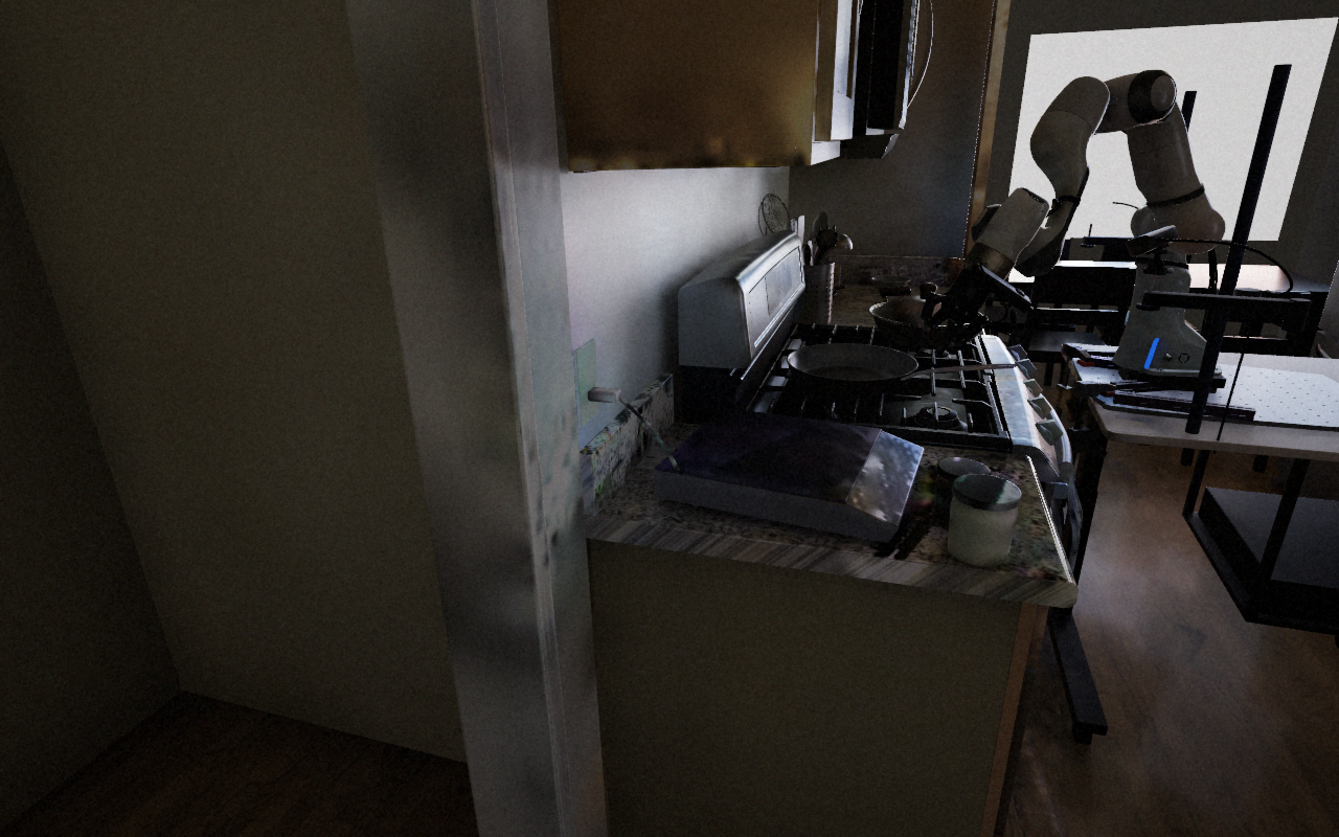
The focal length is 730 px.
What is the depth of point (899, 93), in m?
1.119
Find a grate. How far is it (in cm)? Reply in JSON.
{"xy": [963, 439], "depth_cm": 128.3}
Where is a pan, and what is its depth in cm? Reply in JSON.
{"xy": [827, 366], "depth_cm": 162.1}
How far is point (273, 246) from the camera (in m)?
1.420
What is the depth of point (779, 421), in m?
1.263
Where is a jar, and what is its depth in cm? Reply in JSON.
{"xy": [989, 511], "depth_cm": 90.1}
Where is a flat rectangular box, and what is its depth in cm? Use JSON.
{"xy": [878, 470], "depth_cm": 109.1}
